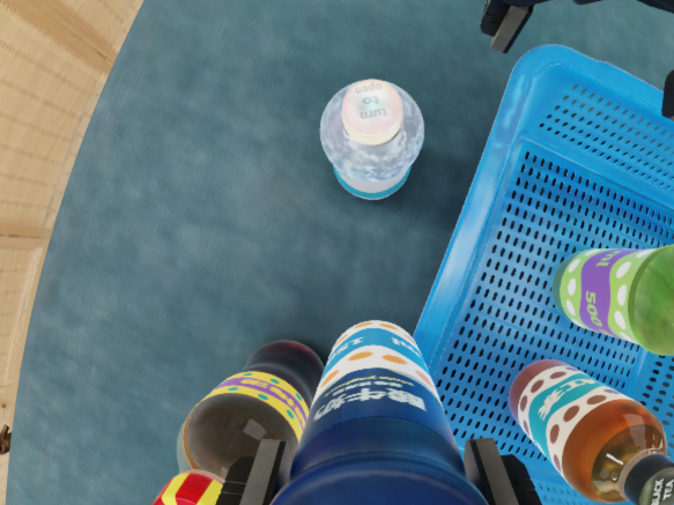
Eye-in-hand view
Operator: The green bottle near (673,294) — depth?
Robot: About 207 mm
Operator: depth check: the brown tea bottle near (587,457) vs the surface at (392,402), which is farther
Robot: The brown tea bottle near (587,457)
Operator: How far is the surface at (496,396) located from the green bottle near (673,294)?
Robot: About 199 mm
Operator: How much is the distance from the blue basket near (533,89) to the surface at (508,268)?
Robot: About 148 mm
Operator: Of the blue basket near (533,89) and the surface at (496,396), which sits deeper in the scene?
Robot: The surface at (496,396)
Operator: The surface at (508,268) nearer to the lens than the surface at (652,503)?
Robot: No
